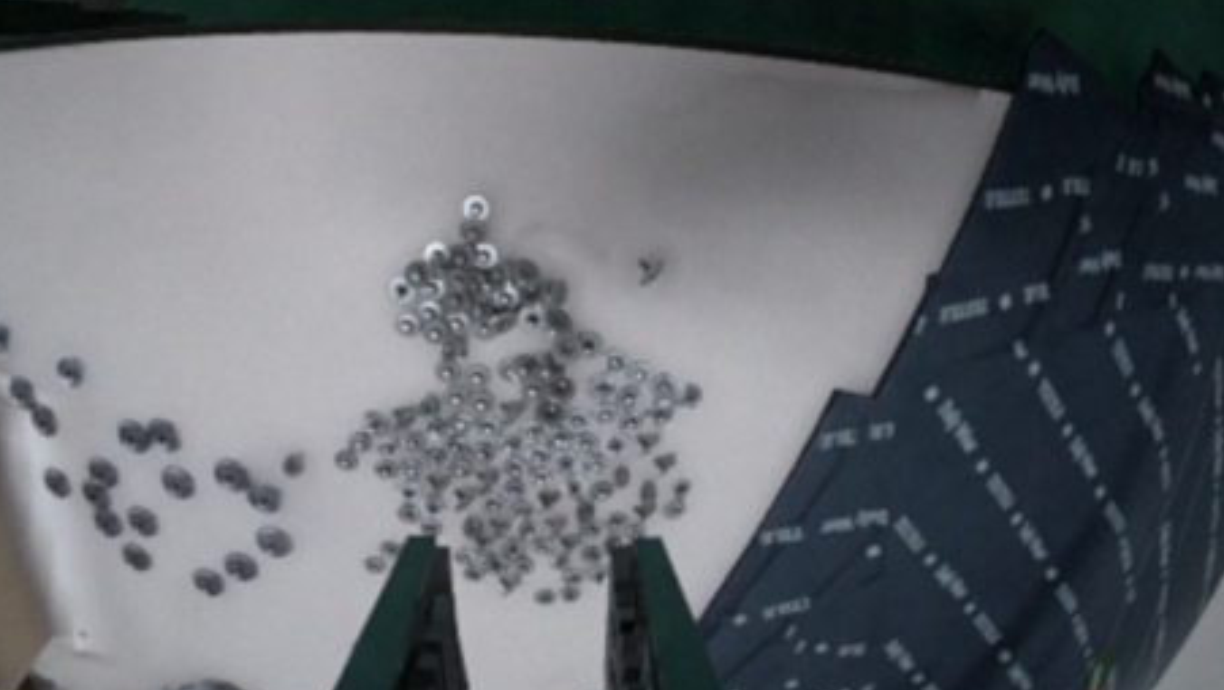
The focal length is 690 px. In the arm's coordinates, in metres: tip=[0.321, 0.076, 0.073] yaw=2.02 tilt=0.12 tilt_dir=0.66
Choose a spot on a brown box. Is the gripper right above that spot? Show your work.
Brown box: pixel (17, 618)
Where the gripper would land: (533, 322)
Gap right in the image ≈ -0.244 m
Gap up in the image ≈ -0.151 m
Image right, in the arm's axes = (cos(yaw), sin(yaw)) = (cos(2.02), sin(2.02)) = (-0.434, 0.901)
Image up, in the arm's axes = (-sin(yaw), cos(yaw)) = (-0.901, -0.434)
Move = gap right · image right + gap up · image up = -0.244 · (-0.434, 0.901) + (-0.151) · (-0.901, -0.434) = (0.242, -0.154) m
Goal = tip + move = (0.321, 0.076) + (0.242, -0.154) = (0.563, -0.078) m
Length of the move = √(0.242² + (-0.154)²) = 0.287 m
Lined up (within 0.02 m)? 0.287 ≥ 0.02, so no
